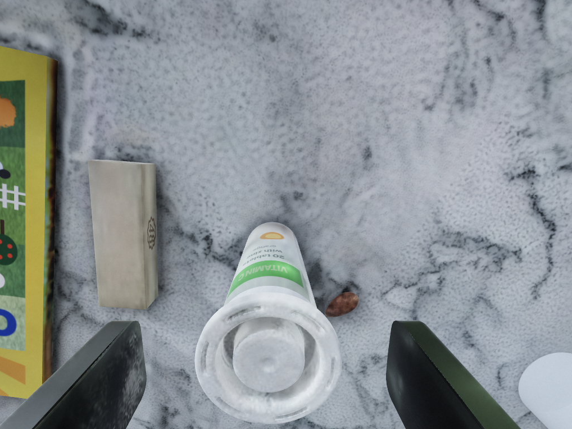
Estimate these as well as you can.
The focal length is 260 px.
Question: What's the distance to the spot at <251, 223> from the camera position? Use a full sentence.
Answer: The spot at <251, 223> has a depth from the camera of 14.0 centimetres.

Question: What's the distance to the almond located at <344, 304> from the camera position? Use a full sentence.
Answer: The almond located at <344, 304> has a depth from the camera of 14.3 centimetres.

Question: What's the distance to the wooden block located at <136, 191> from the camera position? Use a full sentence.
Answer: The wooden block located at <136, 191> has a depth from the camera of 11.9 centimetres.

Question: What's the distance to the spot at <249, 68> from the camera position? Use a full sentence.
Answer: The spot at <249, 68> has a depth from the camera of 12.4 centimetres.

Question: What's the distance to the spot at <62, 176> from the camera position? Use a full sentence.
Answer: The spot at <62, 176> has a depth from the camera of 13.0 centimetres.

